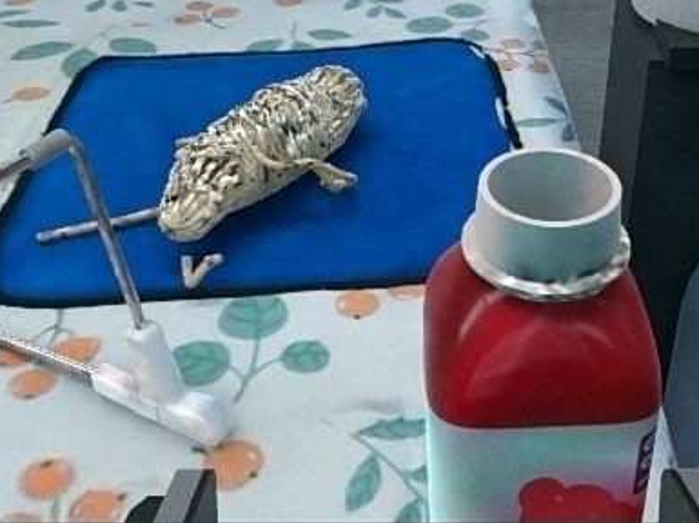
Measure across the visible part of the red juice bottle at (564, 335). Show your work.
Real size ~ 5.6 cm
Edges: (423, 335), (653, 335)
Apparent size = 653 - 423 = 230 px
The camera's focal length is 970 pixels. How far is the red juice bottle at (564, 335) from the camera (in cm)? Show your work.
Distance = focal length * real size / apparent size = 970 * 5.6 / 230 = 23.6 cm
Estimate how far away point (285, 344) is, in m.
0.452
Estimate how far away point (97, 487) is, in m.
0.385
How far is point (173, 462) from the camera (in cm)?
39.5
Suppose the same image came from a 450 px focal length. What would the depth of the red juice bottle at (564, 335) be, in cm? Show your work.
Distance = focal length * real size / apparent size = 450 * 5.6 / 230 = 11.0 cm
